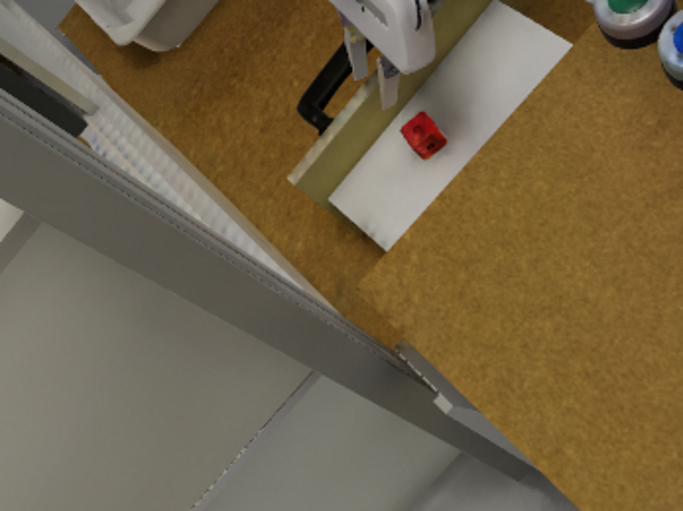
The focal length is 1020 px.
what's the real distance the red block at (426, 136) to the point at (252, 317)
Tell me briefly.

Approximately 444 mm.

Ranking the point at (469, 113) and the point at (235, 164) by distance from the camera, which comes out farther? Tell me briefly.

Looks like the point at (235, 164).

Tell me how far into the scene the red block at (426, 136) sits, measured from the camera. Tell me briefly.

About 1147 mm.

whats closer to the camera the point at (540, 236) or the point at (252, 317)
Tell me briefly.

The point at (252, 317) is the nearer one.

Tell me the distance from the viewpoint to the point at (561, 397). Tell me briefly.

It's 876 mm away.

